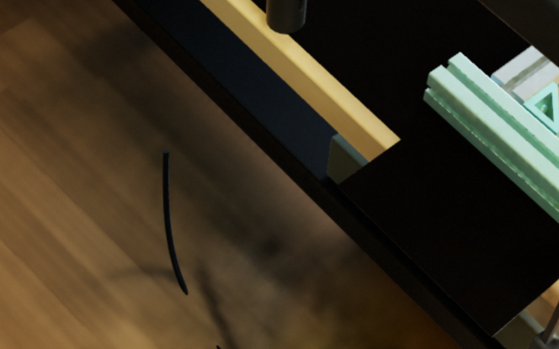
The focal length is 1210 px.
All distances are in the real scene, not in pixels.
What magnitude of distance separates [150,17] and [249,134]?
24.1 centimetres

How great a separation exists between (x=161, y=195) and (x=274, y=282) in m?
0.22

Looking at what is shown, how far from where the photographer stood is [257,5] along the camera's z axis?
108.1cm

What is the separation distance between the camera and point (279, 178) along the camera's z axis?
1.85 metres

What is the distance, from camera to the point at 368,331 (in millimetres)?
1711

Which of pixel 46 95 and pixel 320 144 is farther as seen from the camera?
pixel 46 95

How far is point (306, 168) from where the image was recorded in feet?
5.58

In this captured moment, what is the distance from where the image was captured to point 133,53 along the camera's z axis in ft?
6.46

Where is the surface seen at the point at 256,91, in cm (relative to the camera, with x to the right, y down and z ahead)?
(-3.4, -12.2, 177.3)

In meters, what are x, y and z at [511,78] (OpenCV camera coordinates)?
(0.194, -0.080, 1.000)

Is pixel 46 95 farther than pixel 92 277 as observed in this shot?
Yes

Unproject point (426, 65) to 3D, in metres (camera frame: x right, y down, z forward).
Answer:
(0.128, -0.096, 1.051)

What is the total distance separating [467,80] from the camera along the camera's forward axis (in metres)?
1.00

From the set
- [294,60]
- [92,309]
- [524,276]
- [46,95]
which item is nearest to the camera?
[524,276]

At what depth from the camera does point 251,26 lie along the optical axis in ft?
3.53

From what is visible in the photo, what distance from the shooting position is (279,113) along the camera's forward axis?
5.751 ft

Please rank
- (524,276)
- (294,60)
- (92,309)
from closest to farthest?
1. (524,276)
2. (294,60)
3. (92,309)

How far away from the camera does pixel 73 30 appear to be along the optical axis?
1989mm

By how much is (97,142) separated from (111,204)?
0.376 ft

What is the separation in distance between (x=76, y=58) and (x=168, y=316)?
0.48 m

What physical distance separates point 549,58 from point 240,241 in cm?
137.2

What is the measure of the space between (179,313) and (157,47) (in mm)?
480

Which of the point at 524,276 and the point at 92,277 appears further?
the point at 92,277
